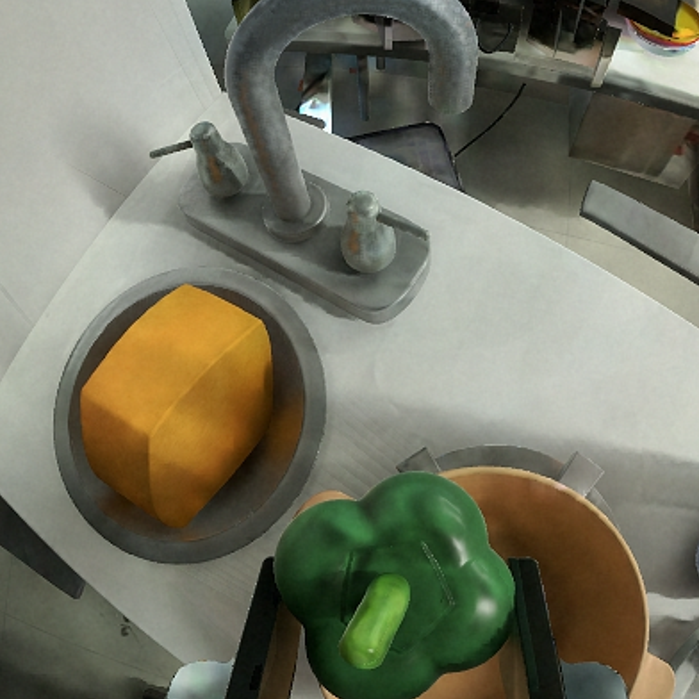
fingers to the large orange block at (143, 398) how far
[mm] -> 161mm
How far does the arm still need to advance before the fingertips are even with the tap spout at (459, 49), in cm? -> 13.7cm
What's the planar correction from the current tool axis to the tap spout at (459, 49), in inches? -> 0.8in right and 4.7in up
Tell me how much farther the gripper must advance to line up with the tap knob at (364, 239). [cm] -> 16.6cm
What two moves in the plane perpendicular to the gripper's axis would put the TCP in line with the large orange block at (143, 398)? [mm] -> 116mm left and 18mm down
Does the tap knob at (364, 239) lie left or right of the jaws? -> left
